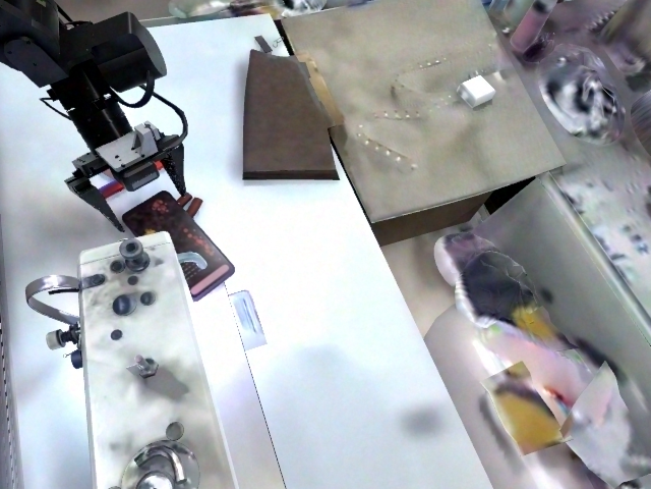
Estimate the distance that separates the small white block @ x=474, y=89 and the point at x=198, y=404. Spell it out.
seven hundred fifty-two millimetres

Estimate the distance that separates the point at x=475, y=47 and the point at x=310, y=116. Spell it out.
four hundred thirty-two millimetres

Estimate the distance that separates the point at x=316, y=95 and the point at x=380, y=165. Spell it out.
one hundred eighty-four millimetres

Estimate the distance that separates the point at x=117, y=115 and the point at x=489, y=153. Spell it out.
six hundred nine millimetres

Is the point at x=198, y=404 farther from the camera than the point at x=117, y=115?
no

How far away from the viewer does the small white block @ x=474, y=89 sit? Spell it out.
eight hundred forty millimetres

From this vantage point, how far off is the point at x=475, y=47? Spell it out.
nine hundred thirty-six millimetres

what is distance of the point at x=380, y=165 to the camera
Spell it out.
seven hundred fifty-seven millimetres

